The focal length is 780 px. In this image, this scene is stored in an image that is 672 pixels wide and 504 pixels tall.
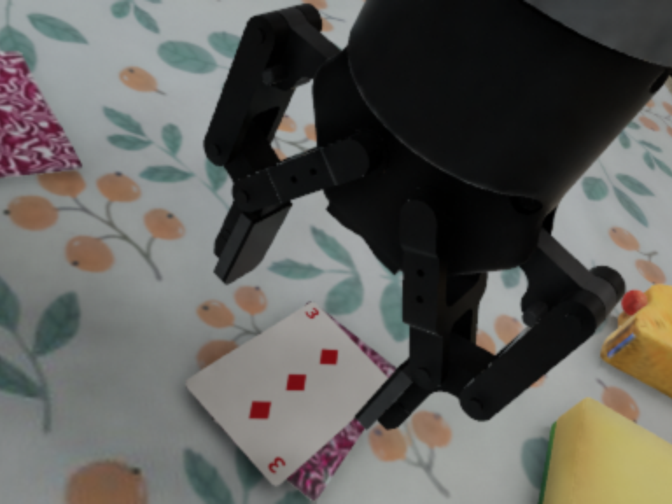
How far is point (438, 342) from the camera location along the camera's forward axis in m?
0.24

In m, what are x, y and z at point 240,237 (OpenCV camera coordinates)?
(-0.035, -0.005, 0.280)

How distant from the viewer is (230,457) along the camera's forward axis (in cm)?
31.2

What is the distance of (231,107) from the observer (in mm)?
256

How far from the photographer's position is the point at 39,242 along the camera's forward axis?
1.110 feet

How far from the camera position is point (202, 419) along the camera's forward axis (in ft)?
1.04

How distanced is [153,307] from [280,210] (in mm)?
94

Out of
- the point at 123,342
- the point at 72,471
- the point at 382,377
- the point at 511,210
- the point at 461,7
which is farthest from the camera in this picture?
the point at 382,377

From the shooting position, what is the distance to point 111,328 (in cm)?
32.6

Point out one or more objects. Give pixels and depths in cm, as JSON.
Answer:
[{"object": "yellow tape measure", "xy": [658, 347], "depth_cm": 43.5}]

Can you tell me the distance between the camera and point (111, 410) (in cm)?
30.2

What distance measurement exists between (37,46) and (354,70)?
28.6 centimetres

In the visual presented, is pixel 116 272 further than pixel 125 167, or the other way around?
pixel 125 167

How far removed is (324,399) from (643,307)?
0.723ft

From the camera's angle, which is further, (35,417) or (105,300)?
(105,300)

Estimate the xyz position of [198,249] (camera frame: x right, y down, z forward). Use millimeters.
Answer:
(-67, -1, 376)

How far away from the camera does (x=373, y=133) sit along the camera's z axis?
0.742 ft
